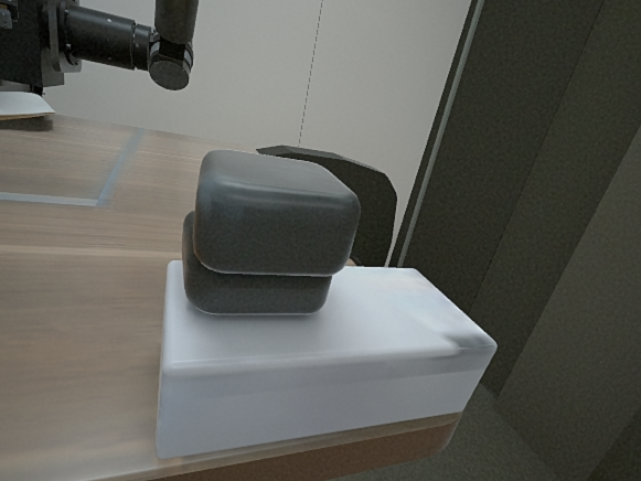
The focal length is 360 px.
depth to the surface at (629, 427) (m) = 1.04
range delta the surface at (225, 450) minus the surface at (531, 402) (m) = -1.18
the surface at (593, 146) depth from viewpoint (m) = 1.23
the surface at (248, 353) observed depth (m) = 0.12
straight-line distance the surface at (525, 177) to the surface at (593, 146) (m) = 0.24
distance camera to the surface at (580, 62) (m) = 1.28
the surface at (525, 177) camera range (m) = 1.44
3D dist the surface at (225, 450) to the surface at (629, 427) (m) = 1.38
